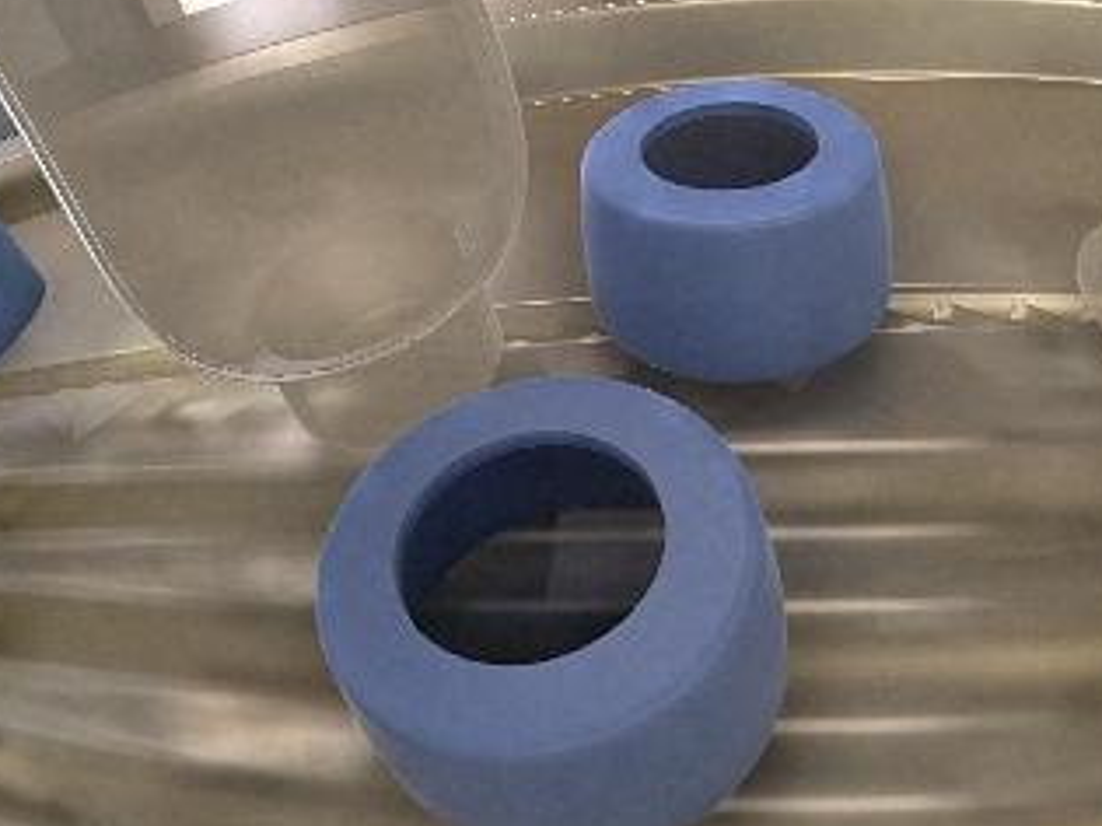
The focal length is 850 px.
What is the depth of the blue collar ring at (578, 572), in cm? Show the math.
Real size ~ 3.6 cm
Edges: (357, 723), (762, 520)
Apparent size = sqrt((762 - 357)**2 + (723 - 520)**2) = 453 px
Depth = focal length * real size / apparent size = 850 * 3.6 / 453 = 6.8 cm
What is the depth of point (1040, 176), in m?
0.121
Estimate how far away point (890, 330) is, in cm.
11.2
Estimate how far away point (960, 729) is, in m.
0.077
